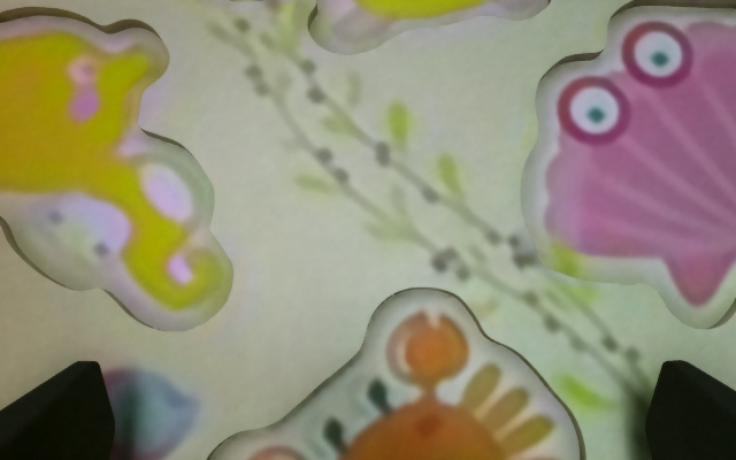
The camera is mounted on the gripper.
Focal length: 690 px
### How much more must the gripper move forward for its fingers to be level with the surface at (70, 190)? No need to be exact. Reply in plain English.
Ignoring sideways offset, the surface at (70, 190) is ahead of the fingertips along the gripper's pointing direction by 4 cm.

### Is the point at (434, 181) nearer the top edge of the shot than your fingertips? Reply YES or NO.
YES.

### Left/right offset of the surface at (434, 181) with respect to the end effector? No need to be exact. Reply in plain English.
The left/right gap between the gripper fingers and the surface at (434, 181) measures 1 cm right.

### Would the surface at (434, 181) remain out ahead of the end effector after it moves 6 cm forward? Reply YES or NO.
NO

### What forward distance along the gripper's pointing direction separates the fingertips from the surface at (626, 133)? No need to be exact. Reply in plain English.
Only counting the approach direction, the surface at (626, 133) is forward of the fingertip plane by 4 cm.

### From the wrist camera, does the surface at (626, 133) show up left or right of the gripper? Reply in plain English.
The surface at (626, 133) is positioned to the gripper's right.

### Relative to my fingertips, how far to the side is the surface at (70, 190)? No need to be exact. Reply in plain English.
In the left-right direction, the surface at (70, 190) is displaced from the claw by 6 cm left.

